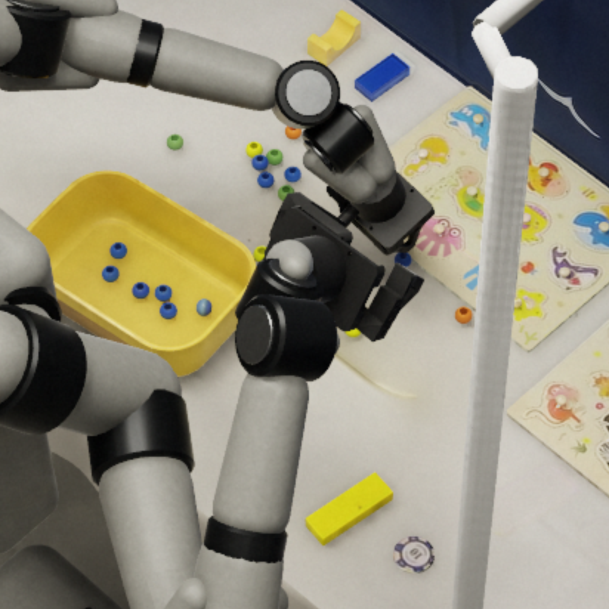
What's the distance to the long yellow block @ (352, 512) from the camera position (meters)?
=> ~2.29 m
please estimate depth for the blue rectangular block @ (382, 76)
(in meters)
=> ~2.62 m
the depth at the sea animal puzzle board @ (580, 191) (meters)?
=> ~2.53 m
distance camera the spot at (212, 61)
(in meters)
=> ~2.21 m
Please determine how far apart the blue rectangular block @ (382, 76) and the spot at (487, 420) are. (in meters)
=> ~1.27 m
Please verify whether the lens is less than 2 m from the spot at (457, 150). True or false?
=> False
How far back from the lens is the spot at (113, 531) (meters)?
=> ~1.91 m
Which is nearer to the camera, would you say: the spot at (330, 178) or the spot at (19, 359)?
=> The spot at (19, 359)
